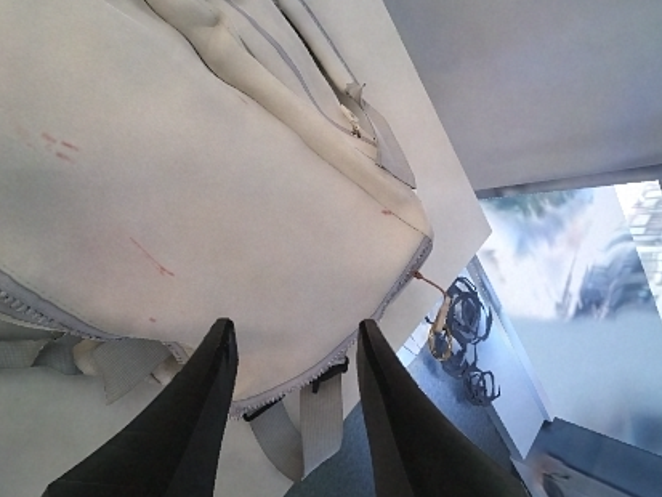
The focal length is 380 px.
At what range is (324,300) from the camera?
243 mm

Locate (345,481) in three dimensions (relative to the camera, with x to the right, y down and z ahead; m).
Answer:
(0.046, 0.816, 1.383)

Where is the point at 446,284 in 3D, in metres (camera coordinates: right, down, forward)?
(0.156, 0.048, 0.533)

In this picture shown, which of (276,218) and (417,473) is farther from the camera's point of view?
(276,218)

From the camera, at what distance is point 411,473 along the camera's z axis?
7.7 cm

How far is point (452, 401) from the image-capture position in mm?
1706

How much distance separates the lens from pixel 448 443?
0.086 metres

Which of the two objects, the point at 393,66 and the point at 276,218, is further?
the point at 393,66

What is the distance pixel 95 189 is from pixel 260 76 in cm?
14.5

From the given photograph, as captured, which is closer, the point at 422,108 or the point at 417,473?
the point at 417,473

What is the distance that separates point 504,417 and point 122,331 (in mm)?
1991

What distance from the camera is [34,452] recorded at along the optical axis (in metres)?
0.274

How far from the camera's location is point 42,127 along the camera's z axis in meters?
0.141

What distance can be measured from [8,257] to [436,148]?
0.488m

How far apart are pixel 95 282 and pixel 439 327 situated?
20.0 centimetres

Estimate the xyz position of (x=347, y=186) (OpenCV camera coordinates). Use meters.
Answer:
(0.011, -0.046, 0.273)

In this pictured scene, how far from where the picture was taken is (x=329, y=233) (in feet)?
0.803

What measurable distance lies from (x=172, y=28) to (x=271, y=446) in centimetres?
37.6

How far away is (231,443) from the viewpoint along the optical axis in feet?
1.186

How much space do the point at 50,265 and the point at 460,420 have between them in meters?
1.878

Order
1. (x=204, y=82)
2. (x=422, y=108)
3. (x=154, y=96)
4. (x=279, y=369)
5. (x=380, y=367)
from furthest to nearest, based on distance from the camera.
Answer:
(x=422, y=108)
(x=279, y=369)
(x=204, y=82)
(x=154, y=96)
(x=380, y=367)

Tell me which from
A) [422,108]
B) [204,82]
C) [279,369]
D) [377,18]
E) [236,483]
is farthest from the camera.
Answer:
[422,108]

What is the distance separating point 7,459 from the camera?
0.869 feet
